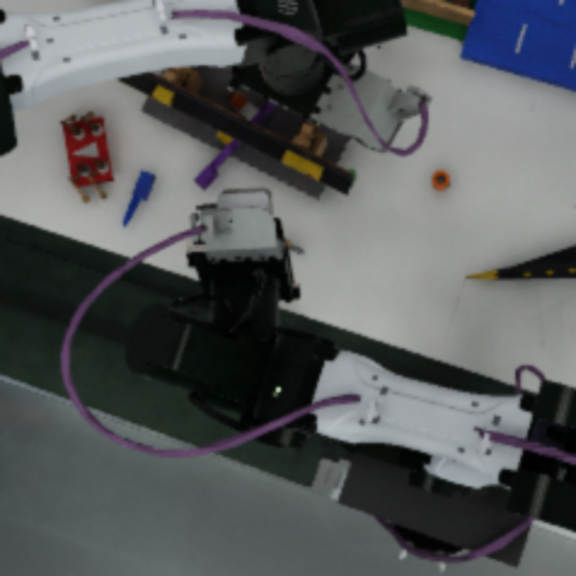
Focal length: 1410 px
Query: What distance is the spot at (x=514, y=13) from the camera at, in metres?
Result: Approximately 1.38 meters.
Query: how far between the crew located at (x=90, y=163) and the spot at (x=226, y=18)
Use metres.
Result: Just about 0.39 meters.
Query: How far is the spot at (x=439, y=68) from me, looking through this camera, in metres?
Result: I'd estimate 1.40 meters.
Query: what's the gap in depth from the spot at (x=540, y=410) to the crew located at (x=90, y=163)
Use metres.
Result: Approximately 0.46 meters.
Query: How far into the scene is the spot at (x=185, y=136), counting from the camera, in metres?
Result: Estimated at 1.41 meters.
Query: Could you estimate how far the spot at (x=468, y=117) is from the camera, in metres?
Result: Around 1.39 meters.
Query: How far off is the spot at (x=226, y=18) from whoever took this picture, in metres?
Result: That's 1.04 meters.
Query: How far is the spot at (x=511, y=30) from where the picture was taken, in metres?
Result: 1.38 meters.
